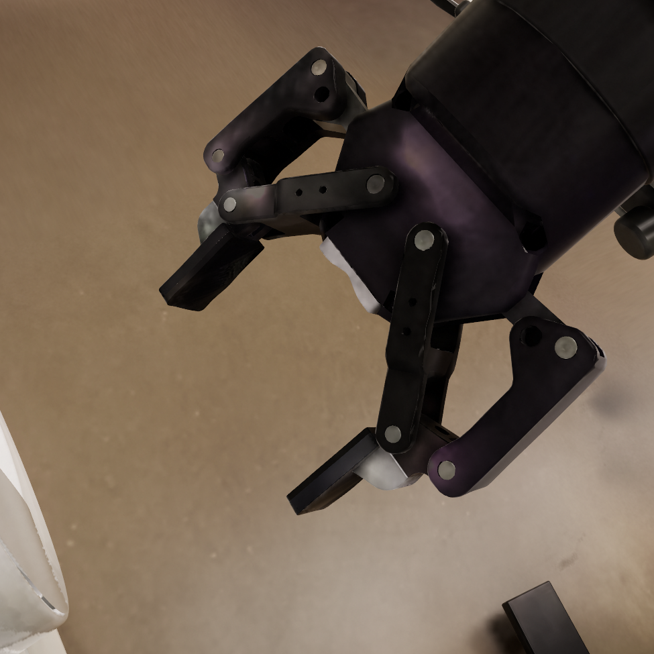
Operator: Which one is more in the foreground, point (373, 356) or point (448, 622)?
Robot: point (448, 622)
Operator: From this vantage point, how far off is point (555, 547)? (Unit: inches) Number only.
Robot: 38.0
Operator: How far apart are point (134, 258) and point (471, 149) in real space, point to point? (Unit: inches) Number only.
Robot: 40.5
